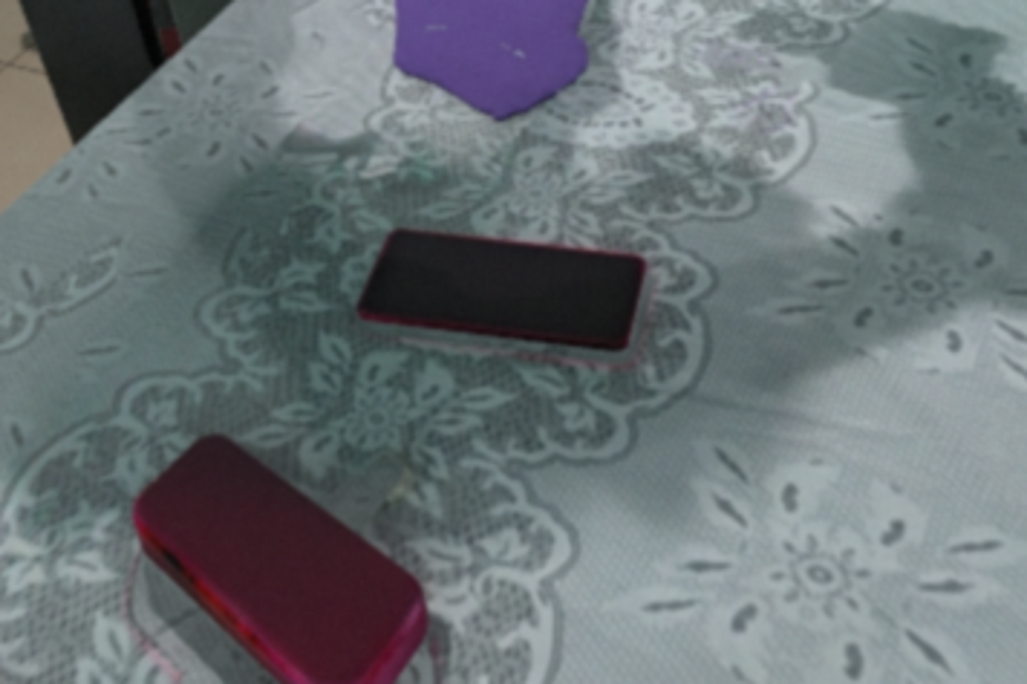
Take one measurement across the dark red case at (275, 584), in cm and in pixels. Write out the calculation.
True size ≈ 7.5 cm
Endpoints: (228, 634), (337, 519)
Size in the image = sqrt((337 - 228)^2 + (634 - 519)^2) = 158 px
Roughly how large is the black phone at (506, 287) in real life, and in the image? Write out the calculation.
True size ≈ 17.1 cm
Endpoints: (370, 271), (640, 304)
Size in the image = sqrt((640 - 370)^2 + (304 - 271)^2) = 272 px
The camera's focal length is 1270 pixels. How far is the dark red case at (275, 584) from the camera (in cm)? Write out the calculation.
Depth = focal length * true size / size in the image = 1270 * 7.5 / 158 = 60.3 cm
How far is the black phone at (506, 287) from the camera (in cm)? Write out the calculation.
Depth = focal length * true size / size in the image = 1270 * 17.1 / 272 = 79.8 cm
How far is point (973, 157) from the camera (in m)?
0.845
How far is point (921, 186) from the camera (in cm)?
83.0
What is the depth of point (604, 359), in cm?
74.9
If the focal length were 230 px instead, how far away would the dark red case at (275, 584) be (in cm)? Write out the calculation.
Depth = focal length * true size / size in the image = 230 * 7.5 / 158 = 10.9 cm
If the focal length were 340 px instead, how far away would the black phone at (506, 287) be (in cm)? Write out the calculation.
Depth = focal length * true size / size in the image = 340 * 17.1 / 272 = 21.4 cm
